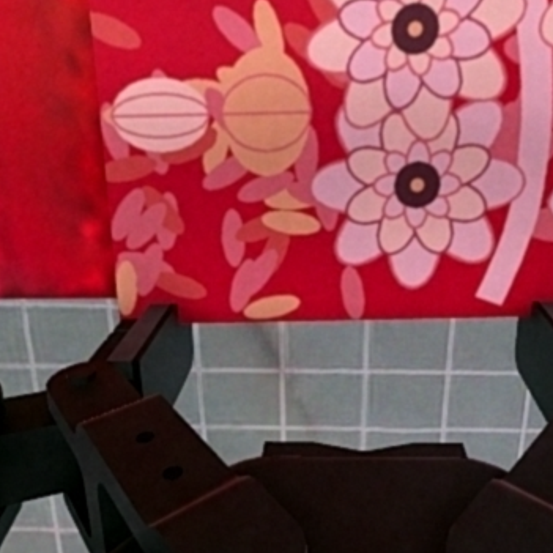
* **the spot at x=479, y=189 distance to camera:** 5 inches.
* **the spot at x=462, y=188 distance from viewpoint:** 5 inches.
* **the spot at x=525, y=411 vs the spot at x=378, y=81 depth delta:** 9 inches.
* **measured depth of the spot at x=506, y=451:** 14 inches.
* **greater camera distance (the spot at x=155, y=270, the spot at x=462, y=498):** The spot at x=155, y=270.
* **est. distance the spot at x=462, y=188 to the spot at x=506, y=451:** 11 inches.
